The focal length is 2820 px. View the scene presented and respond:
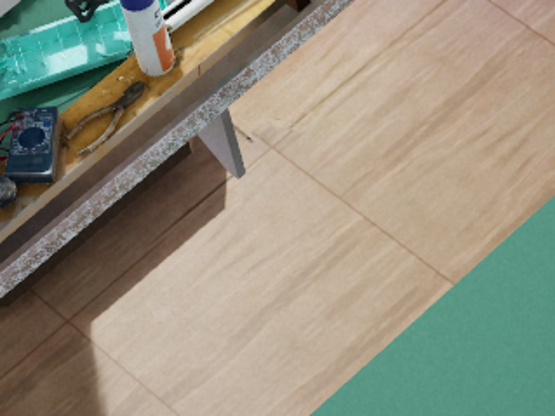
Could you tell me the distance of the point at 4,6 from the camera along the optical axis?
3.958 metres

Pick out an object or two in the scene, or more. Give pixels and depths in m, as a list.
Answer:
- dark cutting pliers (127, 98): 4.330 m
- blue multimeter (33, 164): 4.257 m

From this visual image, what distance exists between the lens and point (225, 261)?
17.856ft

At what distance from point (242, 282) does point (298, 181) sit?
0.254 m

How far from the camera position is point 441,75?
5.631 meters

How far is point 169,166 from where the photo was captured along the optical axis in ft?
18.138

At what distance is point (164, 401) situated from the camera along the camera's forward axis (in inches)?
207.64

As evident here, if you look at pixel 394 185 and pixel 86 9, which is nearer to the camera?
pixel 86 9

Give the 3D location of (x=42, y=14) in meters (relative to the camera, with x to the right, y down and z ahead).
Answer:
(-0.381, -0.313, 4.562)

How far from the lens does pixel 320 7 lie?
455.3 centimetres

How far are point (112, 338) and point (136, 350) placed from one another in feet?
0.192

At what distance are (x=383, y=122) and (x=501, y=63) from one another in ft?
0.883

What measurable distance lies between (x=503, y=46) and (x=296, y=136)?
457mm

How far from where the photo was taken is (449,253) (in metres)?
5.372

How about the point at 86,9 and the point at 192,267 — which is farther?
the point at 192,267

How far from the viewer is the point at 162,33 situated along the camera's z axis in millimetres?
4295

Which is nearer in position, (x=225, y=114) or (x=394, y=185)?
(x=225, y=114)

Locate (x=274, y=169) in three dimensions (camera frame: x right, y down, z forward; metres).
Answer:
(-0.007, -0.075, 5.557)
